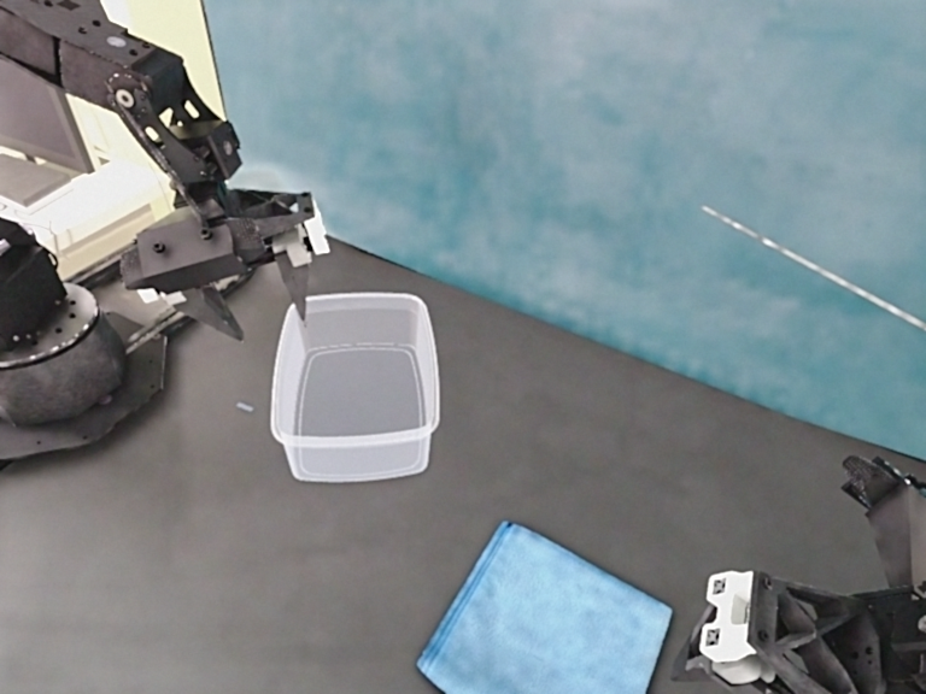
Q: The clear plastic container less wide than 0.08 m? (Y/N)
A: N
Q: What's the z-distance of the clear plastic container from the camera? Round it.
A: Approx. 0.65 m
